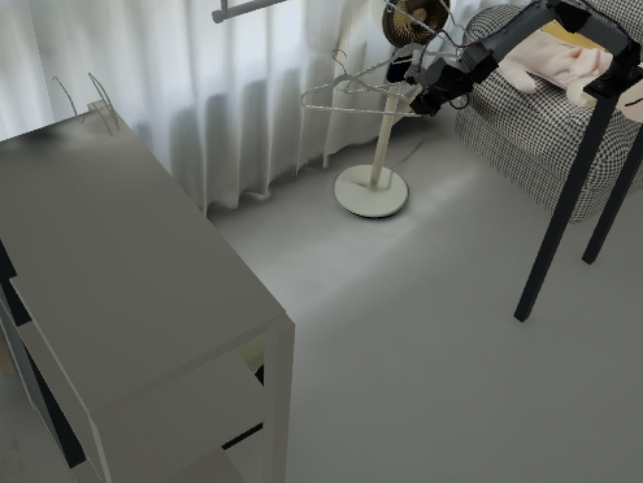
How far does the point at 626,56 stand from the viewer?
2.11 meters

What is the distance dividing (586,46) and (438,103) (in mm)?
1417

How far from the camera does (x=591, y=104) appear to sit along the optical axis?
9.880 ft

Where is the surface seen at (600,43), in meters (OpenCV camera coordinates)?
(0.731, -0.518, 2.062)

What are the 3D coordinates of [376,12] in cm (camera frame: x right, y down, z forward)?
(18.5, -77.5, 265.4)

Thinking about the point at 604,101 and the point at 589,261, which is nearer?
the point at 604,101

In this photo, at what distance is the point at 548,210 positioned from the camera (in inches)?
130.74

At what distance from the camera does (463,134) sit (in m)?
3.57

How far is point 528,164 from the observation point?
330.0cm

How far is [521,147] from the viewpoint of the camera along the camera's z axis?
321.0 centimetres

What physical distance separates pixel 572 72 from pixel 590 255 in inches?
28.91

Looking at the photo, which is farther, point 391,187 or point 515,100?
point 391,187

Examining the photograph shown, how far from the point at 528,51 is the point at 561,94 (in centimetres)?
21.5

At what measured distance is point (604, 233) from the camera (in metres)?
3.08

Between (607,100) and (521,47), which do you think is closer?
(607,100)

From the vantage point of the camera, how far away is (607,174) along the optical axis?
3013 mm

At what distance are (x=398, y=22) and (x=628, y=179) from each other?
1031 mm
